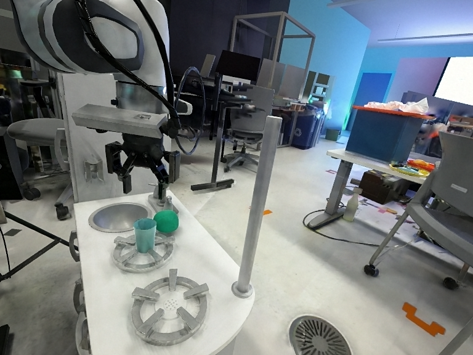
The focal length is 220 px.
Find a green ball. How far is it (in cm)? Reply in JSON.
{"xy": [168, 224], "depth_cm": 59.2}
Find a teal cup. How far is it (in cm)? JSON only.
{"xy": [143, 225], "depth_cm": 53.1}
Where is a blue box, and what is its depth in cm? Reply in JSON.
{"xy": [396, 140], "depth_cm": 121.3}
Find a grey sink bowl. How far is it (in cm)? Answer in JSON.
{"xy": [118, 220], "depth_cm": 71.3}
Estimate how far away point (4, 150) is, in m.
1.278
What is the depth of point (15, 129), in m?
1.182
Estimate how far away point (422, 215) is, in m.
0.964
